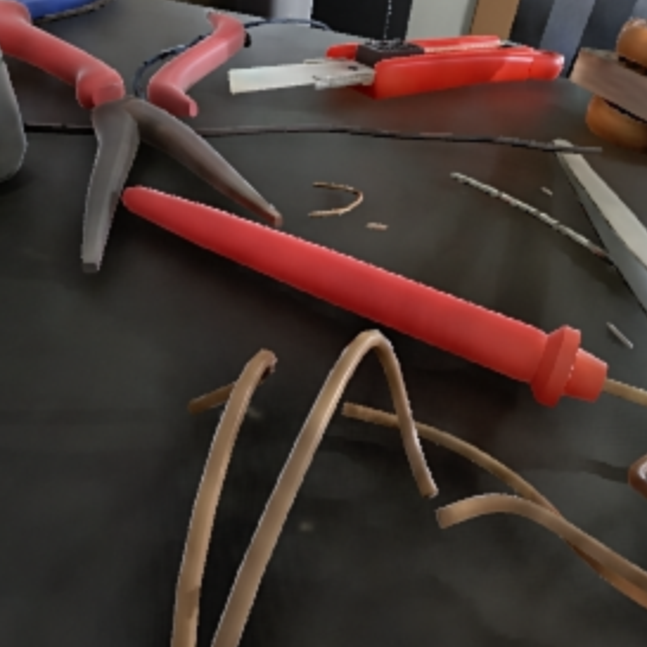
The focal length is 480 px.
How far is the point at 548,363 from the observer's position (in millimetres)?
69

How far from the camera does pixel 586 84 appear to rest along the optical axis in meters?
0.181

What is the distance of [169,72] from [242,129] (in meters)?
0.027

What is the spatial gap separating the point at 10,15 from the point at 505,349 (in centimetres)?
18.0

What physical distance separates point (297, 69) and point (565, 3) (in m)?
0.430

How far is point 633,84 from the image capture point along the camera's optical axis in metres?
0.160

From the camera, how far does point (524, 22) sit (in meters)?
0.469

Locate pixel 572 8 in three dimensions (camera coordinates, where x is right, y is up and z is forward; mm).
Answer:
(258, 326, 421)

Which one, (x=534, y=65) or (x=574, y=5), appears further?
(x=574, y=5)

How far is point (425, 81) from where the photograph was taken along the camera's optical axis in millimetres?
187

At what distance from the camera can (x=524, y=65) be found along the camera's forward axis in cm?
21.9

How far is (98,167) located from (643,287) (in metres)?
0.119

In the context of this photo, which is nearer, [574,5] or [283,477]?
[283,477]

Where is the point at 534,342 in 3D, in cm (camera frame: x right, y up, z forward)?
(3.4, -0.2, 7.1)

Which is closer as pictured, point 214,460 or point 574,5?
point 214,460

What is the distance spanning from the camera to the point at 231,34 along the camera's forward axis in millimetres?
163

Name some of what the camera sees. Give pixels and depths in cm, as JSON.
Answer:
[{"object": "red handled pliers", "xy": [84, 72], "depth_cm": 12.9}, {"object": "red utility knife", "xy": [453, 65], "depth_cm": 19.2}, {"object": "steel tweezers", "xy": [645, 257], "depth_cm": 9.1}, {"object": "red test probe", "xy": [577, 370], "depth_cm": 6.8}]

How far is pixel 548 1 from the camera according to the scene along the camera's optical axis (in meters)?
0.425
